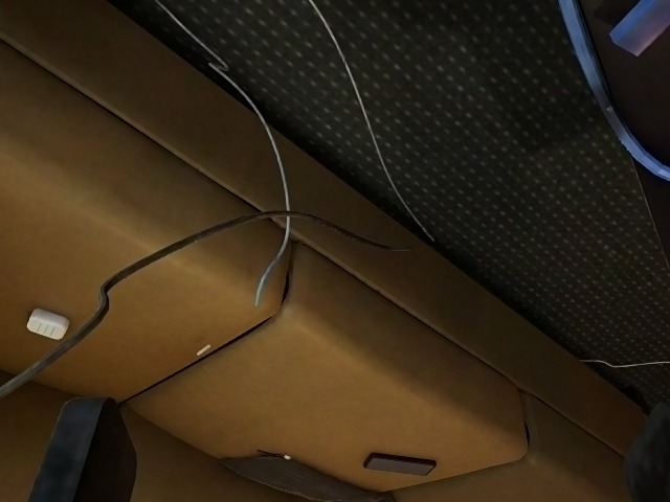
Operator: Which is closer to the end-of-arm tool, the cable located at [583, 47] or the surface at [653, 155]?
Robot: the cable located at [583, 47]
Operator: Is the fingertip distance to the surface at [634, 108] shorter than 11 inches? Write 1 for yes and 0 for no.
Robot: 1
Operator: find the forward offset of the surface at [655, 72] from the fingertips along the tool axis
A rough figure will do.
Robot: Roughly 7 inches ahead of the tips.
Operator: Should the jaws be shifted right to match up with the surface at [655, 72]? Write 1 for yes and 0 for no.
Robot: 1
